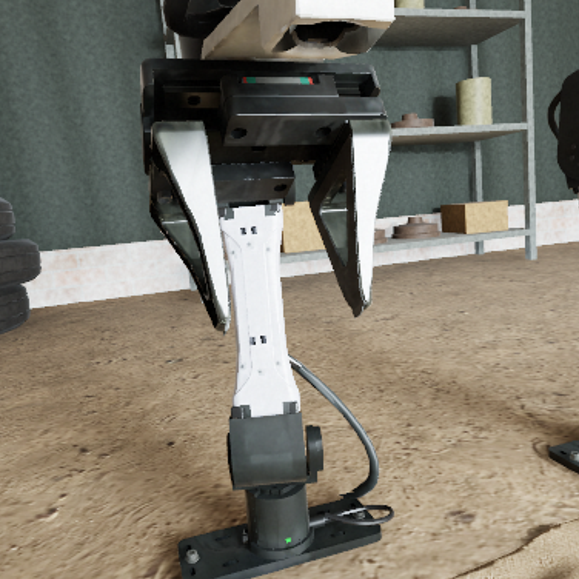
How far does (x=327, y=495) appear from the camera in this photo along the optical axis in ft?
2.010

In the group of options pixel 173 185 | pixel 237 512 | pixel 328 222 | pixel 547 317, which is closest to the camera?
pixel 173 185

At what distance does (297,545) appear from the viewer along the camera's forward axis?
496mm

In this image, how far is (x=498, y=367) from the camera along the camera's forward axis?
1.040m

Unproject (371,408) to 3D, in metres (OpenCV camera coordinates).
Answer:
(0.137, 0.199, 0.872)

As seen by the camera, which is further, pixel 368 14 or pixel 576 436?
pixel 576 436

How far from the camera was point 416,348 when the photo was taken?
1.216 metres

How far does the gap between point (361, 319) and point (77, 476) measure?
0.986m

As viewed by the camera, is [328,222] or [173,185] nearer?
[173,185]

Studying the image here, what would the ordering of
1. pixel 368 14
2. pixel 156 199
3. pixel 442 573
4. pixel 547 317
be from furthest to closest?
pixel 547 317
pixel 442 573
pixel 156 199
pixel 368 14

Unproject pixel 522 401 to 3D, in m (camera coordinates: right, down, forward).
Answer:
(0.378, 0.180, 0.853)

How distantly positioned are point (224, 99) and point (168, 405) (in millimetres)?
856

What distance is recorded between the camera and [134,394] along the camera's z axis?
1.048 m

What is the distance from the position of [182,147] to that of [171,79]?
0.113 feet

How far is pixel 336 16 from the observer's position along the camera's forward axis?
0.432 feet

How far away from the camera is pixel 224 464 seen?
28.29 inches

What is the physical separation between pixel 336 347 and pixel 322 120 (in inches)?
43.33

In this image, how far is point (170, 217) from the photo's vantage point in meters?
0.224

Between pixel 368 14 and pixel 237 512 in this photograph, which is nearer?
pixel 368 14

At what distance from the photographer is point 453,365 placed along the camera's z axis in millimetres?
1073

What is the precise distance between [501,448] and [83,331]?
1393 millimetres

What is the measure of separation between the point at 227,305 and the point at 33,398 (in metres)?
1.051

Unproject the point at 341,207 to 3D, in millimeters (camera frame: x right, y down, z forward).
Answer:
(25, -41, 250)
